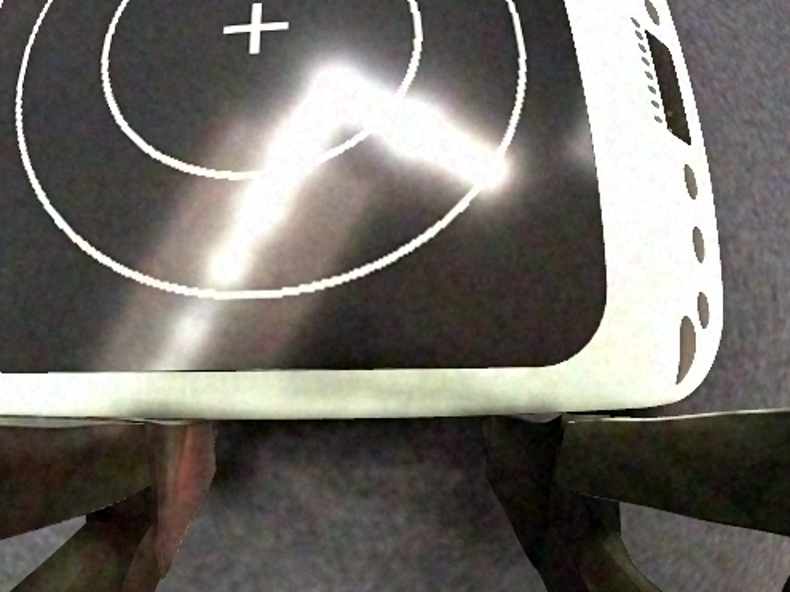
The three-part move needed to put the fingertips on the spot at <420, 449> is 1.7 cm to the right, 0.8 cm down and 0.9 cm forward.
